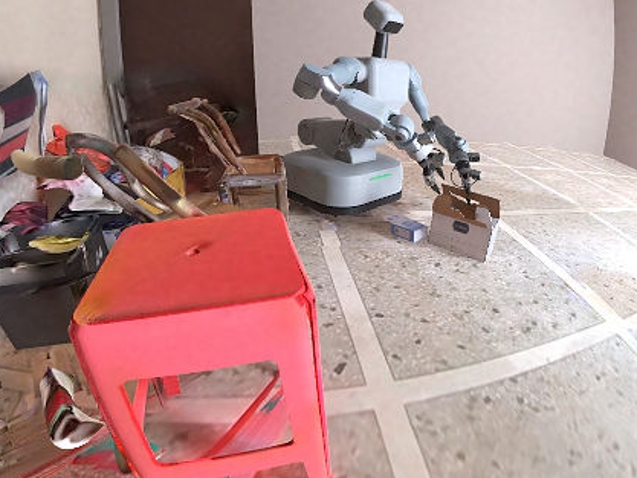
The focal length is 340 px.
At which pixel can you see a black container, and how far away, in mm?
[74,278], 747 mm

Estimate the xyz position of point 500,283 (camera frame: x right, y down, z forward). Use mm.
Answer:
(724, 173, 1209)

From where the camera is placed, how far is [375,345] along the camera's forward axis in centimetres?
93.6

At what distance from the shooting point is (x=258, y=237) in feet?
1.556

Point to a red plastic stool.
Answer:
(243,278)

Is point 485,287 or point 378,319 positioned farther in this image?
point 485,287

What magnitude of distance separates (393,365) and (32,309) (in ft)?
3.525

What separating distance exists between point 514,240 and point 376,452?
1329mm

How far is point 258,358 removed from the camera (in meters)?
0.363

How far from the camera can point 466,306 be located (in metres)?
1.091

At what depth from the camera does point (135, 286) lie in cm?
35.6

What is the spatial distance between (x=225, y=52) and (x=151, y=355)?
6.147ft

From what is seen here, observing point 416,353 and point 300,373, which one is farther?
point 416,353

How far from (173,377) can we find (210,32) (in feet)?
5.925

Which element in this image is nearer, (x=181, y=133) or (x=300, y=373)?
(x=300, y=373)

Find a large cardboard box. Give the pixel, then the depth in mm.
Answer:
(469, 231), 1338 mm

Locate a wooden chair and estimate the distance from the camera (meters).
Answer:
(168, 202), 0.604 meters

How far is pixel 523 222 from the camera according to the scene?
1.741 metres

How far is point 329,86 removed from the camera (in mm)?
1047

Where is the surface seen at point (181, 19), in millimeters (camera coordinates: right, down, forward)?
(-764, -1282, 1557)

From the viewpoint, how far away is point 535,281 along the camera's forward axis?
47.64 inches
